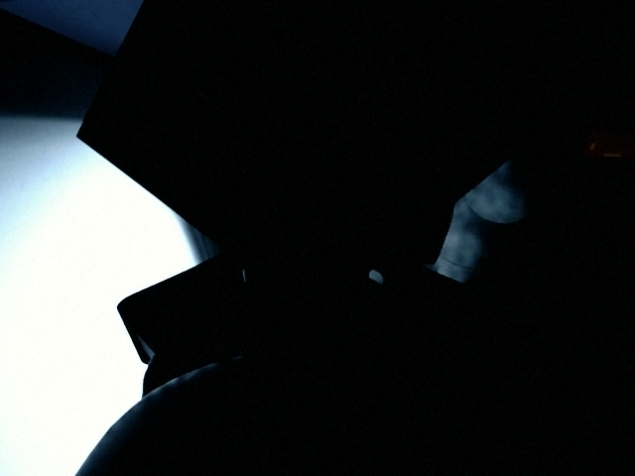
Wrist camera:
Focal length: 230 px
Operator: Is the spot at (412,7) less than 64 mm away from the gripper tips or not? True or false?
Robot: false
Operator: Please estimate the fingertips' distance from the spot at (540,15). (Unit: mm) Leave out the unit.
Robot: 170
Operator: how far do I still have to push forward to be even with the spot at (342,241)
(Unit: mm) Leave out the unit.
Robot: 7
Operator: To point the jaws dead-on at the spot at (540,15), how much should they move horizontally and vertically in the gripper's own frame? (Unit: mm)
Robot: right by 122 / up by 118
